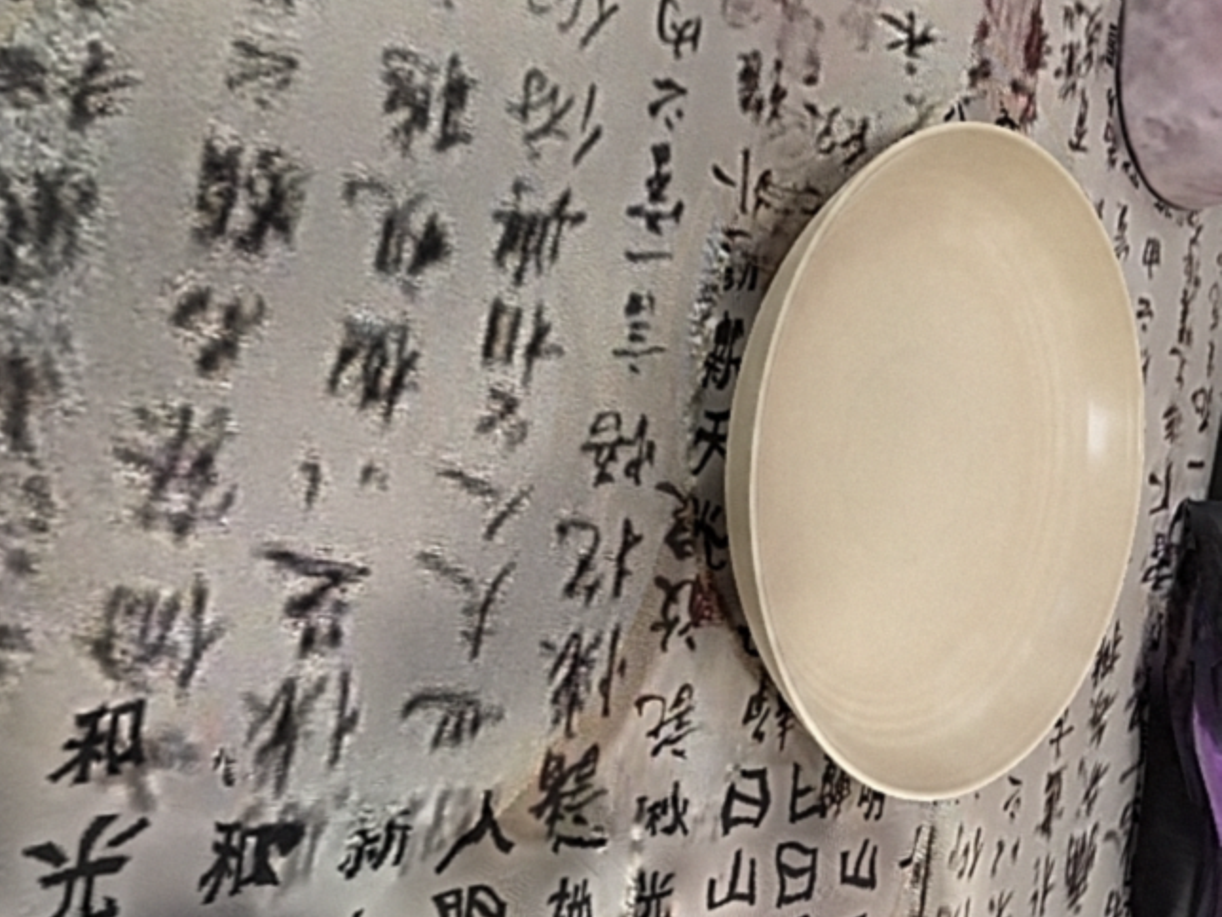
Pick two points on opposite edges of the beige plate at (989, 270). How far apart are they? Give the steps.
True span ~ 19.3 cm
Opposite edges: (934, 125), (934, 799)
Span in the image = 799 - 125 = 674 px
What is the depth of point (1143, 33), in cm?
36.3
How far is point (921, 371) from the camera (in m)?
0.305
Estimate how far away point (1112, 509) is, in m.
0.338
